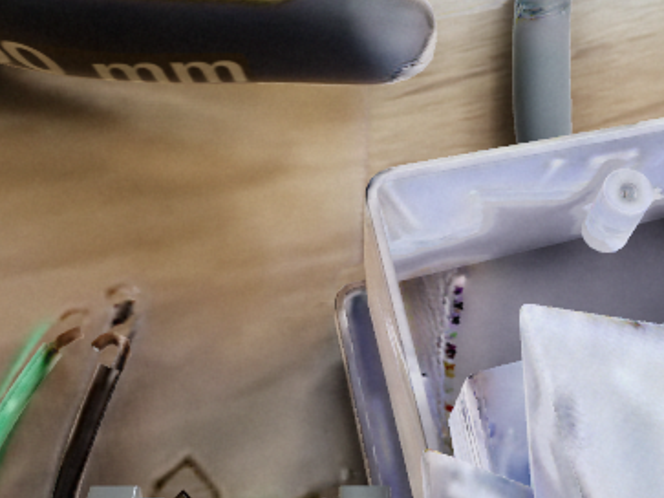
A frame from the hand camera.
[request] What's the camera's distance to point (275, 64), in meters?
[reply] Roughly 0.160 metres.
[request] What's the length of the vector from point (406, 240) to point (207, 44), in meters?
[reply] Roughly 0.046 metres.
[request] So how far away from us is point (406, 240) in this picture, in meters?
[reply] Roughly 0.146 metres.
[request] Work out which of point (97, 50) and point (644, 334) is closer to the camera.
[reply] Point (644, 334).
[request] How much distance separates the camera from point (207, 44), in meters?
[reply] Roughly 0.157 metres.
[request] Depth to point (233, 19), please. (in meters)
[reply] Roughly 0.153 metres.
[request] Let me know the depth of point (74, 17). (in meters)
[reply] Roughly 0.156 metres.
